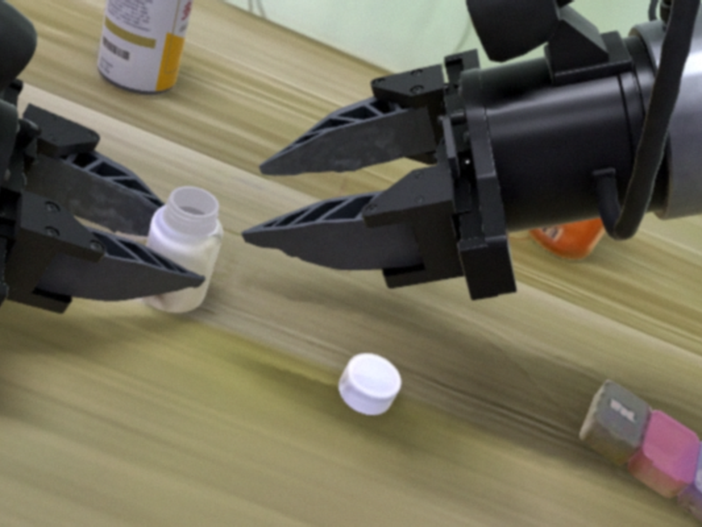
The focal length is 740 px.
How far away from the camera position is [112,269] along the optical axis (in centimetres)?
30.3

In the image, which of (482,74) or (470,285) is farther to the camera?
(482,74)

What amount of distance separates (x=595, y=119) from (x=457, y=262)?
0.231 ft

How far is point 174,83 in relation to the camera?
0.506 meters

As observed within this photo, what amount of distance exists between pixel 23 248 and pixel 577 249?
0.365 meters

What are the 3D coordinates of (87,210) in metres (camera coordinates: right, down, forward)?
(-0.121, -0.024, 0.343)

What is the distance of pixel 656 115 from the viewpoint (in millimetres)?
206

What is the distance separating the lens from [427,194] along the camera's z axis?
258 millimetres

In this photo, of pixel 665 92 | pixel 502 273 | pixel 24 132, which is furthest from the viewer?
pixel 24 132

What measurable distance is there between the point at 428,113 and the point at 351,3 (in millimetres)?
350

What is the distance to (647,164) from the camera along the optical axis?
0.215 metres

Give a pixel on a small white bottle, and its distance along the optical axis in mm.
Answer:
(183, 243), 329 mm

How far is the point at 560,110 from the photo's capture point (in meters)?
0.262

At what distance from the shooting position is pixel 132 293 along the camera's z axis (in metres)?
0.320

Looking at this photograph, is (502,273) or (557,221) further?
(557,221)

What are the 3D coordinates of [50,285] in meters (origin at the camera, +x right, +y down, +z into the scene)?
(-0.119, 0.009, 0.296)

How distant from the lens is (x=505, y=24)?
0.813 feet

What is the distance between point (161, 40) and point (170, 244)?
0.639 ft
